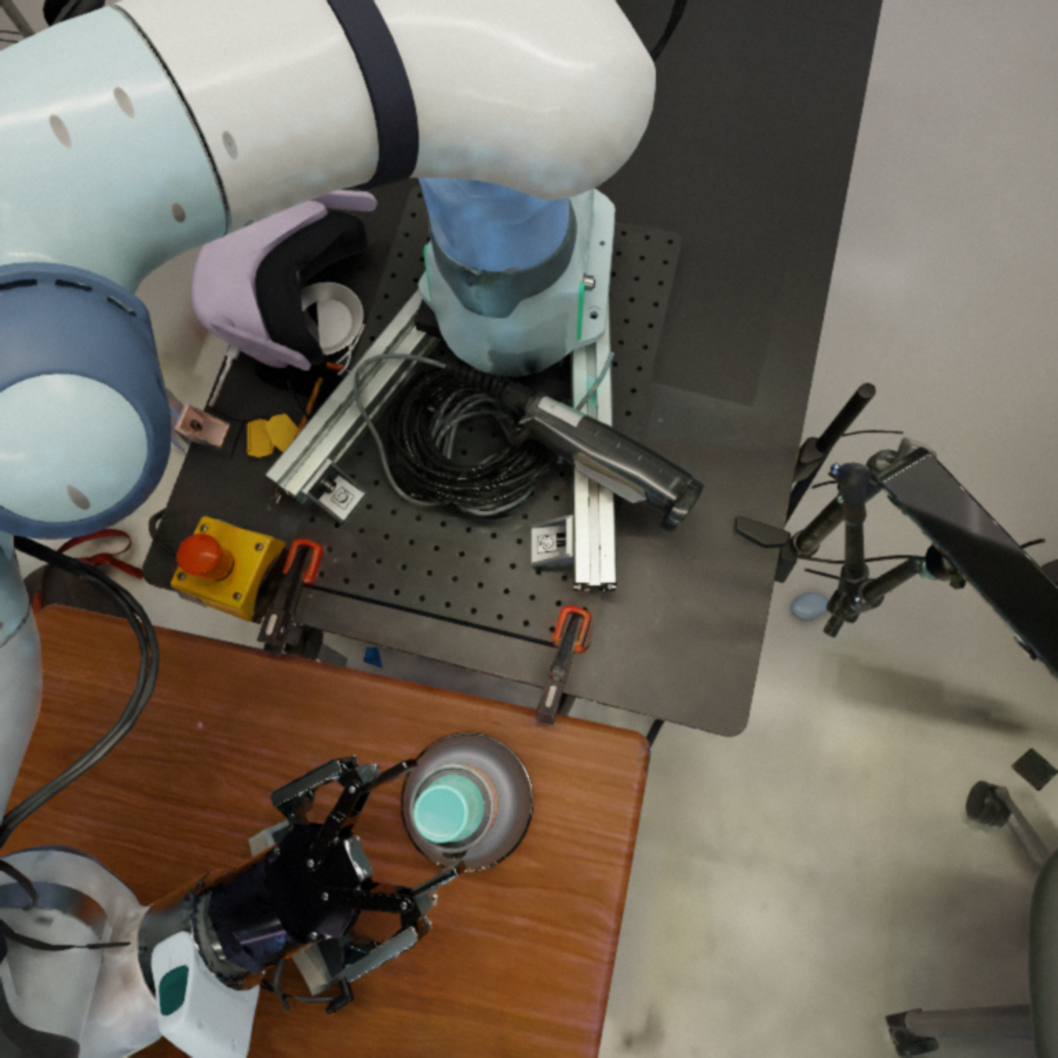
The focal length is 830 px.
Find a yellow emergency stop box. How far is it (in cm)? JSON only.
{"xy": [241, 557], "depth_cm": 75.7}
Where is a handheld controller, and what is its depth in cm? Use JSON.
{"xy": [666, 481], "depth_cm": 73.3}
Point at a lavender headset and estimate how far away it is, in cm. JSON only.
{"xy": [259, 266], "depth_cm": 83.0}
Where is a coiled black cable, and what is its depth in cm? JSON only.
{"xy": [407, 407], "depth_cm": 80.6}
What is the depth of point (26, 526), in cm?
36.3
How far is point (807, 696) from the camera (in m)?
1.500
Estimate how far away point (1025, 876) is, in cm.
141.0
